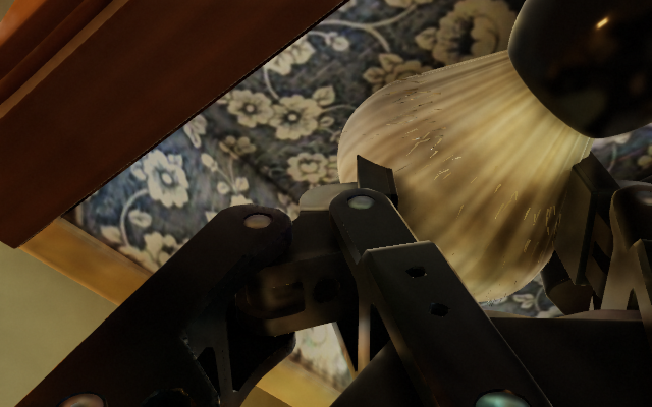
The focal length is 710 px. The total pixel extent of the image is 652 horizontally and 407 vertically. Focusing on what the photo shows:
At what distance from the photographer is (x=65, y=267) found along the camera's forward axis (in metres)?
0.140

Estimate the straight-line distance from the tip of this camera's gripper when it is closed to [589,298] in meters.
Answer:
0.056

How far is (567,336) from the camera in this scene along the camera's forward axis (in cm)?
9.6

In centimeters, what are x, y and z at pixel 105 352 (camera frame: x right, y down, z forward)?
(-2.8, 1.9, 9.0)

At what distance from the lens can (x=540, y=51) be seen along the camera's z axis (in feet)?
0.435

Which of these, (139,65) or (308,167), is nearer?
(139,65)

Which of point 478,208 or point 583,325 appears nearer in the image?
point 583,325

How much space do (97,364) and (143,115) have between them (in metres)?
0.042

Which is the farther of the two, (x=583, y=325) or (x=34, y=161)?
(x=34, y=161)

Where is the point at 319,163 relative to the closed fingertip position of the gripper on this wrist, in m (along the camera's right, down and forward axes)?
(-0.034, -0.001, 0.020)

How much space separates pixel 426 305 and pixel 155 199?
0.082m

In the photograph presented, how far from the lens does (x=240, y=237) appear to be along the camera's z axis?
116 millimetres

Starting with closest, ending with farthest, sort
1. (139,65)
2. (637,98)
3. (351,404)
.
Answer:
(351,404), (139,65), (637,98)

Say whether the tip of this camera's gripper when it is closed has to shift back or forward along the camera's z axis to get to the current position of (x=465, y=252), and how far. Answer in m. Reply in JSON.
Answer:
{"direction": "back", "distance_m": 0.029}

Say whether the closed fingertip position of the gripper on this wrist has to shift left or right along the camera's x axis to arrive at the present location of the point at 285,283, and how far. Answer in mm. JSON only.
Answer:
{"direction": "left", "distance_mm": 39}

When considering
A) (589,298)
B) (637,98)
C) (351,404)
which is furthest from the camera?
(589,298)

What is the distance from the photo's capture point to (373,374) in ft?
0.298

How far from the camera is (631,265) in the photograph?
10.7cm

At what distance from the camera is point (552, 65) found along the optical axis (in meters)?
0.131

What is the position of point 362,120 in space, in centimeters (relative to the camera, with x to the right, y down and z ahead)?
(0.8, -1.8, 15.5)

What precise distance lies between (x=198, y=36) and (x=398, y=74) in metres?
0.078

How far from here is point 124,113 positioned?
0.370ft

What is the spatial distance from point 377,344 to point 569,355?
1.10 inches

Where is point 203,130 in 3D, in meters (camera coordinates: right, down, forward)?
(-0.031, -0.019, 0.181)

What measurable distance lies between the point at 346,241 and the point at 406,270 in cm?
1.8

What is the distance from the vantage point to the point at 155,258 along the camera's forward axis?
14.7 centimetres
